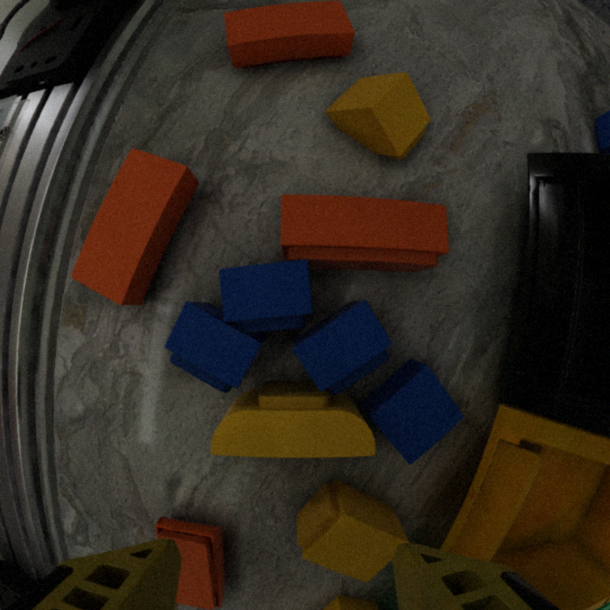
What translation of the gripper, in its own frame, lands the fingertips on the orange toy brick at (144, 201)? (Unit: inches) Using the gripper's own axes, the move from the fingertips to the orange toy brick at (144, 201) is 2 inches left, 4 inches up and 3 inches forward.
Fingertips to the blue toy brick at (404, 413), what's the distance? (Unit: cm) The gap is 7 centimetres.
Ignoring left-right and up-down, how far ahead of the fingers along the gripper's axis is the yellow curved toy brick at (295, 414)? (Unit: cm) Around 4 centimetres to go.
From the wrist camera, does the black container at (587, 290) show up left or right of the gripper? Right.
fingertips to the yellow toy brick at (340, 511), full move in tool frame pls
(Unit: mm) In the end effector's own frame, reaching the yellow toy brick at (340, 511) takes a move of 23 millimetres right, 15 millimetres down and 33 millimetres forward.
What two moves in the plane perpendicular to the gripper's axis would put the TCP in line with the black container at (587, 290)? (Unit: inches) The in-plane displacement from the gripper axis to the black container at (587, 290) amounts to 7 inches right and 3 inches up.
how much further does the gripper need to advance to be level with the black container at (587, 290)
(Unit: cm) Roughly 8 centimetres.
